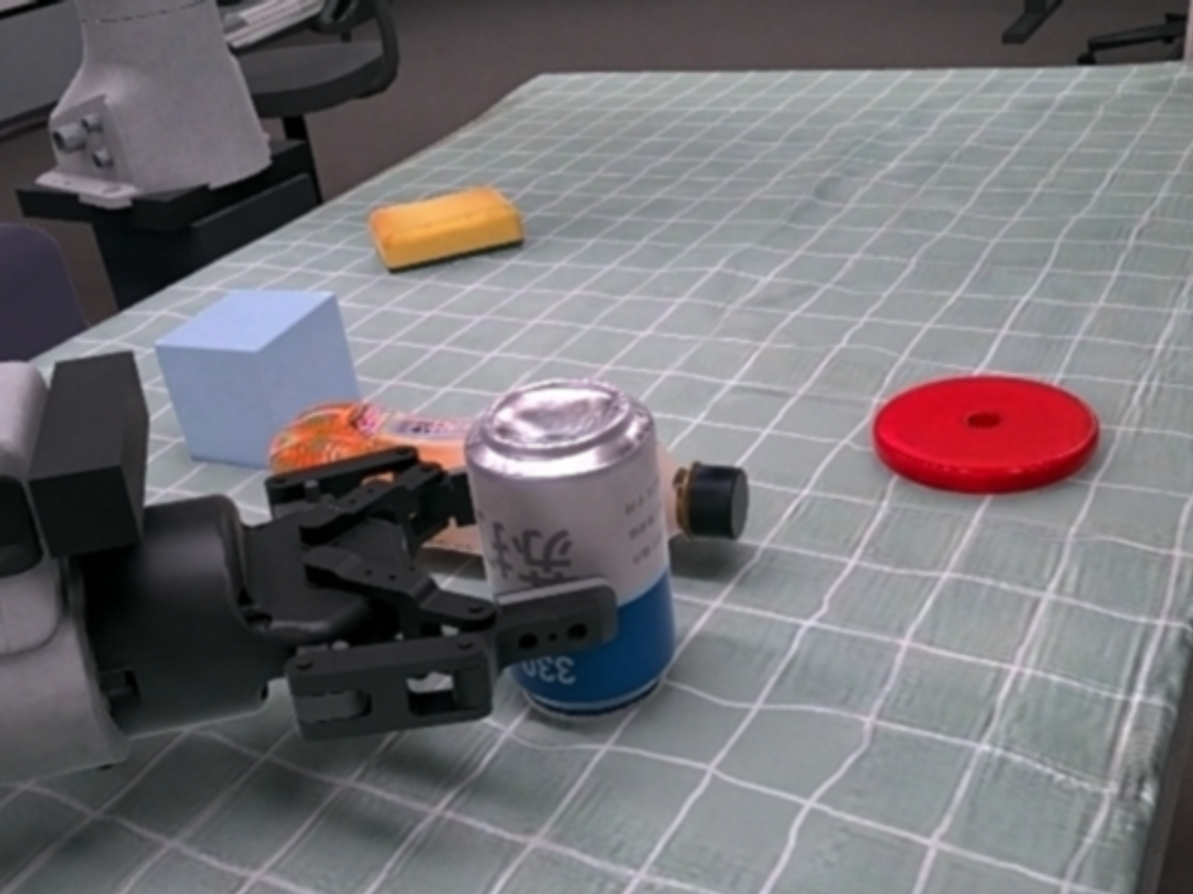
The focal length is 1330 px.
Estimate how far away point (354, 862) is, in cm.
43.1
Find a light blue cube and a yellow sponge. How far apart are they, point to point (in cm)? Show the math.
Light blue cube: at (231, 403), depth ≈ 66.7 cm
Yellow sponge: at (436, 222), depth ≈ 91.3 cm
Gap across the image ≈ 16.7 cm
Depth gap = 91.3 − 66.7 = 24.6 cm
Total distance = √(gap across the image² + depth gap²) = √(16.7² + 24.6²) = 29.7 cm
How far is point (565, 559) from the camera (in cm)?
43.1
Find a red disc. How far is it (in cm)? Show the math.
Position in the image: (926, 427)
Opposite edges: (872, 434), (1097, 434)
Size in the image = 1097 − 872 = 225 px
Real size ≈ 9.5 cm
Distance = focal length × real size / size in the image = 1330 × 9.5 / 225 = 56.2 cm
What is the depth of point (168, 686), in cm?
41.1
